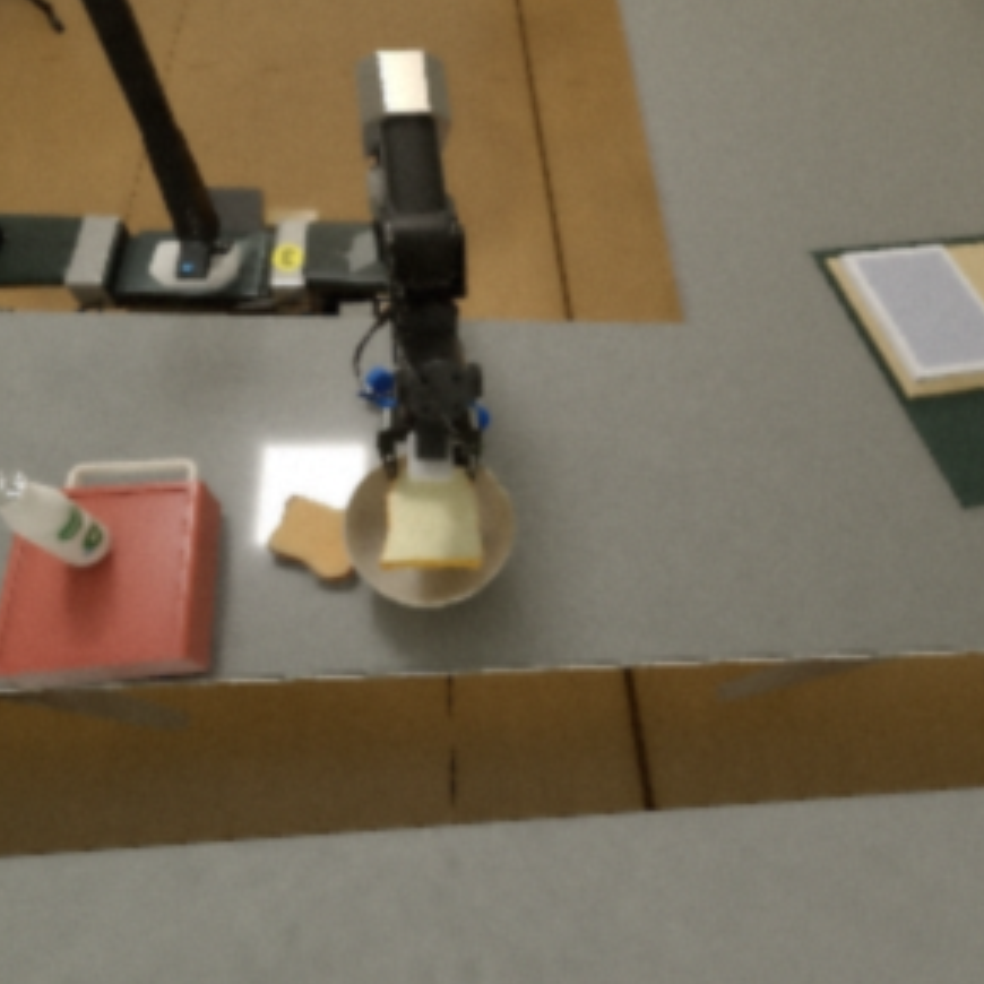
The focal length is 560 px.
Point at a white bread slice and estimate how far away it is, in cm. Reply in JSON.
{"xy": [429, 514], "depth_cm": 62.0}
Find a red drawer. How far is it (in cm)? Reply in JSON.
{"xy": [113, 622], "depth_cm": 59.2}
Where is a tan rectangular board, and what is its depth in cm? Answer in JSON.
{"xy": [978, 273], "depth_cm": 100.3}
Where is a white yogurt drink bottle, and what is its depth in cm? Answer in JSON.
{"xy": [35, 503], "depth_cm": 51.3}
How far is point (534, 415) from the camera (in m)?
0.827
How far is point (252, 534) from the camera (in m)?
0.722
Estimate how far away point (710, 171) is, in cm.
108.6
